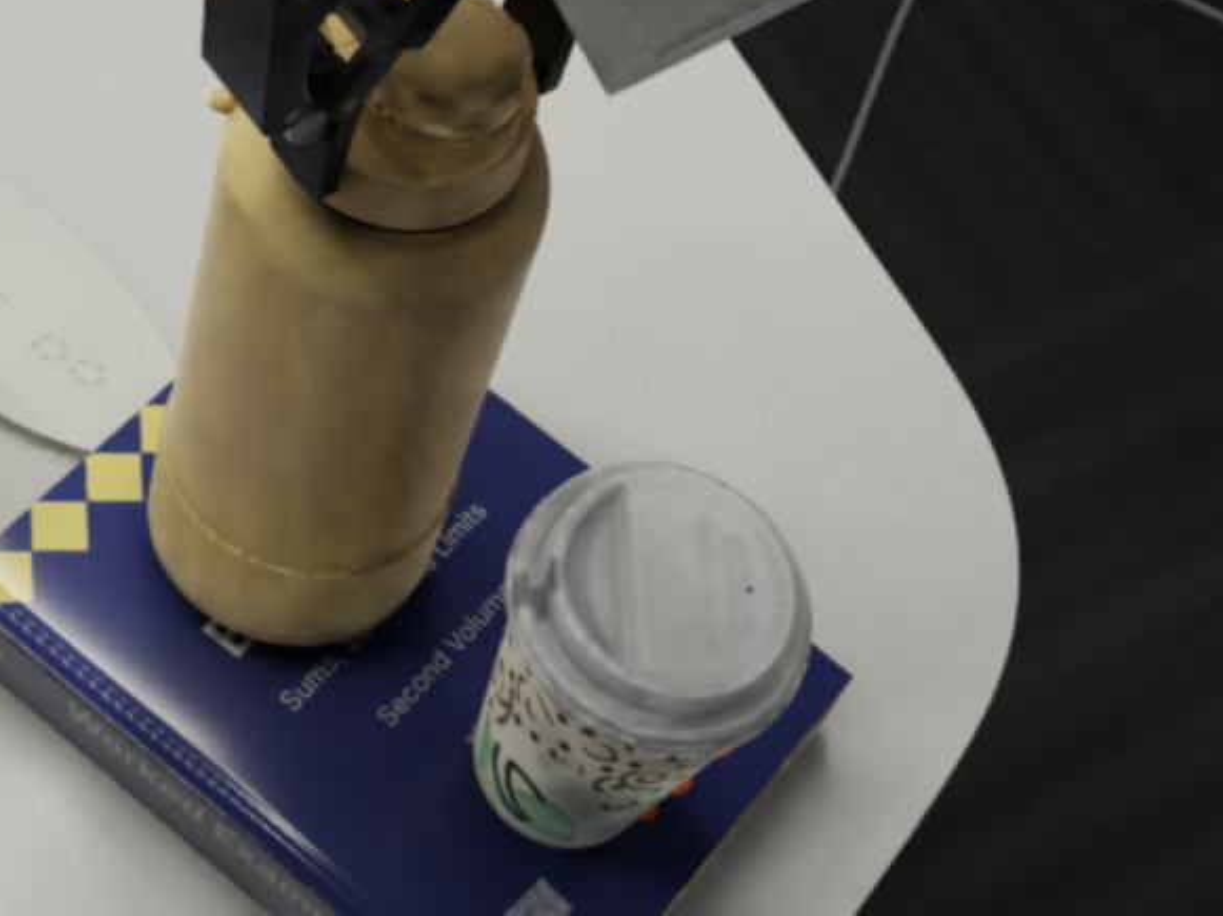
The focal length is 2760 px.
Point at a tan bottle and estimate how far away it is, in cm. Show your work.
Position in the image: (358, 428)
Edges: (183, 335), (483, 398)
Apparent span = sqrt((483 - 183)^2 + (398 - 335)^2) = 307 px
Real span ≈ 8.8 cm
Depth = focal length * real span / apparent span = 2760 * 8.8 / 307 = 79.1 cm
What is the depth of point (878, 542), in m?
1.018
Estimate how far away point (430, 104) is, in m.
0.673
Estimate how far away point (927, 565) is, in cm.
101.7
